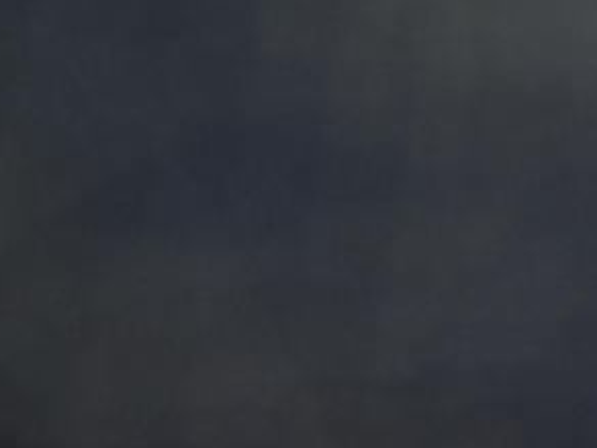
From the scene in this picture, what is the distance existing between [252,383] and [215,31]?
2.3cm

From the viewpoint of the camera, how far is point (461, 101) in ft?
0.313

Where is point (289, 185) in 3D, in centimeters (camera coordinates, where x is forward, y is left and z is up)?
(9.6, 0.1, 0.2)

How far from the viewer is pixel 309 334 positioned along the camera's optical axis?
0.328 ft

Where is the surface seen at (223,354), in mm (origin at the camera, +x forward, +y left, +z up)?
(100, 5, -8)

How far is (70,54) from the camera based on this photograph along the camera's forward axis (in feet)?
0.302

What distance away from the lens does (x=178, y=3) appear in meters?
0.092

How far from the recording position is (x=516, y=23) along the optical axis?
0.308ft

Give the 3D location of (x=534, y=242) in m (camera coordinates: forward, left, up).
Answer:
(0.099, -0.014, -0.001)

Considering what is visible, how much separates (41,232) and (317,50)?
0.066 ft

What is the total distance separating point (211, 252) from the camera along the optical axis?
0.320 feet

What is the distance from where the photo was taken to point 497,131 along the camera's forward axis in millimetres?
96

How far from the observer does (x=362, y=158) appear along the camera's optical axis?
0.096 metres

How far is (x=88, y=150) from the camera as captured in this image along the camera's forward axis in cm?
9.4

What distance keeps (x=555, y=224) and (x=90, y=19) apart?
31mm

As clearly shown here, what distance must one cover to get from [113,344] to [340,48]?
2.4 centimetres
